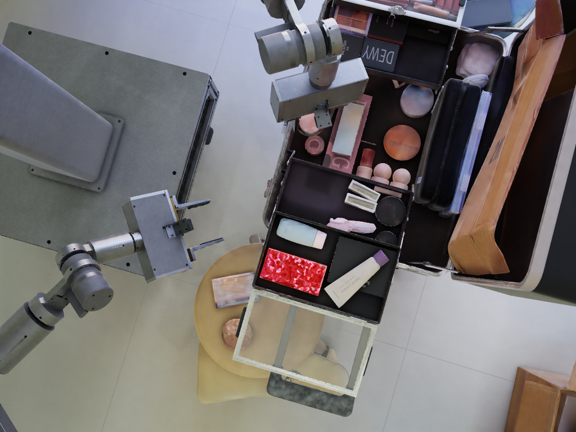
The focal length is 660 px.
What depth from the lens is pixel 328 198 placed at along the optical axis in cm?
136.7

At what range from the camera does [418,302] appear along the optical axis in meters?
1.96

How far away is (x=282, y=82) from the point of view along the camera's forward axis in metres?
1.14

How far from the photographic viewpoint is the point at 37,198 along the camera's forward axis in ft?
5.26

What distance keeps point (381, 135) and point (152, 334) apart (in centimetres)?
96.3

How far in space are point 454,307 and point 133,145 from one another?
1.04 m

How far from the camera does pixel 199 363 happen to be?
64.80 inches

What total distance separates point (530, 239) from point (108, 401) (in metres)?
1.38

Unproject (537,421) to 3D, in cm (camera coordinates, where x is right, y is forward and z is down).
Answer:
(63.0, 167.0, 51.8)

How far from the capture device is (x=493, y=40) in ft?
4.58

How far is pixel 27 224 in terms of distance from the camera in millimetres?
1598

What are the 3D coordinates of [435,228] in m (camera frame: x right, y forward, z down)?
(0.323, 1.452, 0.028)

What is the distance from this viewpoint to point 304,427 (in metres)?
1.95

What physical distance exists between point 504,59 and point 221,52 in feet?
3.15

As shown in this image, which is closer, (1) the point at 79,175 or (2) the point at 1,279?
(1) the point at 79,175

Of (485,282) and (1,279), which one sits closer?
(485,282)

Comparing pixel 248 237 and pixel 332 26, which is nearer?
pixel 332 26
